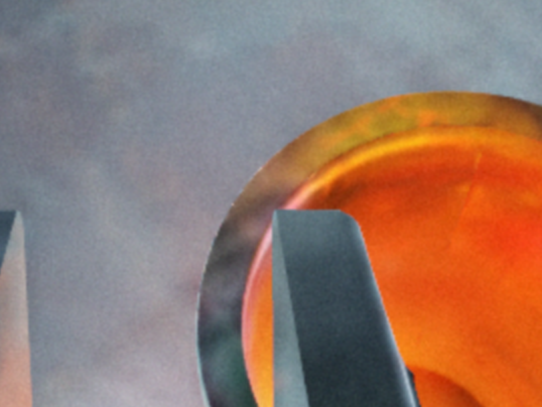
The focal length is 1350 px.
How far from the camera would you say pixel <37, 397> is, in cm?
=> 18 cm
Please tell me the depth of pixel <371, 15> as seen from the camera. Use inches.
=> 8 in
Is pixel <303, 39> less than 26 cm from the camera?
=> yes
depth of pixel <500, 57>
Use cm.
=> 21 cm
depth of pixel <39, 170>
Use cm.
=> 20 cm
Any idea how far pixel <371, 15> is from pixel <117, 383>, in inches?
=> 3 in
